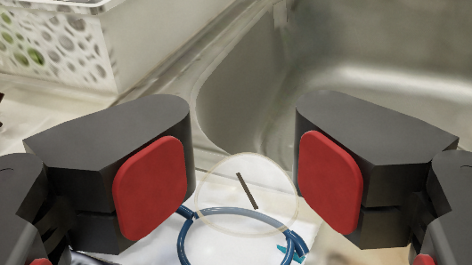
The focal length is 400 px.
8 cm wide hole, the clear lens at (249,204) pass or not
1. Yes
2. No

1. Yes

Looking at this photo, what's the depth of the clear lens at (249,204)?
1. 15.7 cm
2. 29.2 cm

1. 15.7 cm

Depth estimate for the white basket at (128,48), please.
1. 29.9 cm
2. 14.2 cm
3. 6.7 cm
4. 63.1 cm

1. 29.9 cm

